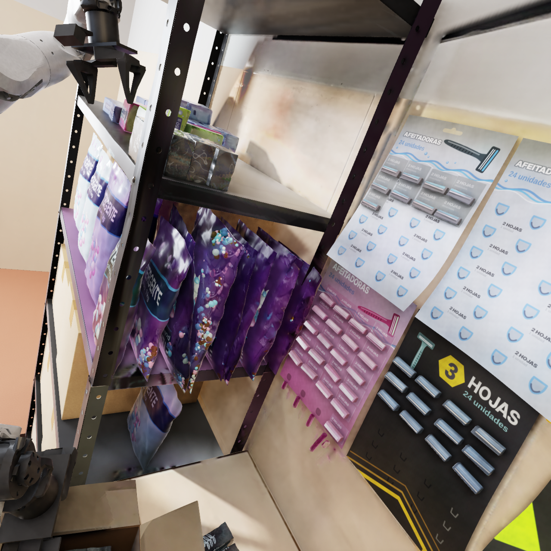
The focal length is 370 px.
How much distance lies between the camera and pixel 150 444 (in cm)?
89.5

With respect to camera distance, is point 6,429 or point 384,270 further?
point 384,270

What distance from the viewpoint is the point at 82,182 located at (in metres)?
1.11

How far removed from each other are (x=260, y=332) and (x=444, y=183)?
45.4 cm

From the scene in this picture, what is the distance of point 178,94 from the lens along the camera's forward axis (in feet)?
1.64

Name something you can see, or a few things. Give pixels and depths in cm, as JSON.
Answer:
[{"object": "white razor display card", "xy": [443, 159], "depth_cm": 60.4}]

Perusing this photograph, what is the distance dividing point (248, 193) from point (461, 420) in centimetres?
50.3

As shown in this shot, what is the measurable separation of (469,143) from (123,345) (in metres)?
0.67

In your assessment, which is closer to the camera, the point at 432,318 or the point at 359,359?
the point at 432,318

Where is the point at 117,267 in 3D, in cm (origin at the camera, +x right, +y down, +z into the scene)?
(-25.2, -1.3, 59.1)

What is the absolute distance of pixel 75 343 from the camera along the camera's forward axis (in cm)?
92.3

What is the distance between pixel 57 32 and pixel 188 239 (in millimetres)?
421

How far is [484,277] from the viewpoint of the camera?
20.95 inches

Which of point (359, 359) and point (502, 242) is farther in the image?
point (359, 359)

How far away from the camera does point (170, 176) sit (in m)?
0.57

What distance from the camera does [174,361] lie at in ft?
2.29

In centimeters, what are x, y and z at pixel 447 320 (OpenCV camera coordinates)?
(25.9, 6.8, 55.8)

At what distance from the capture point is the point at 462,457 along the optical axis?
0.55 m
